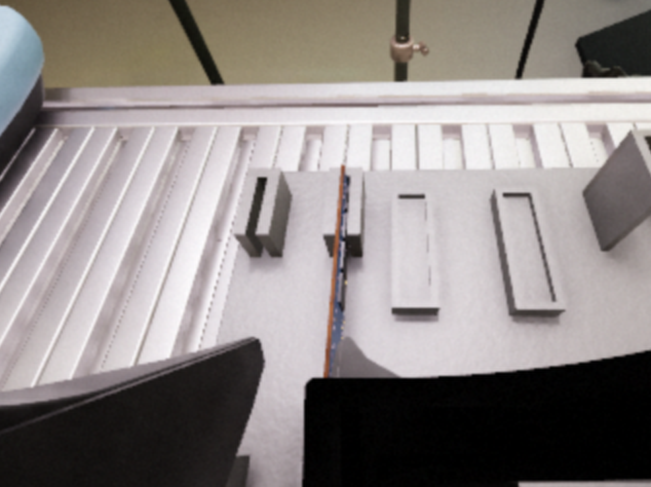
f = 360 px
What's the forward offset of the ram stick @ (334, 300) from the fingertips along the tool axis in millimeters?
18 mm
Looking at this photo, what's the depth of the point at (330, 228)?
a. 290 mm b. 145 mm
b
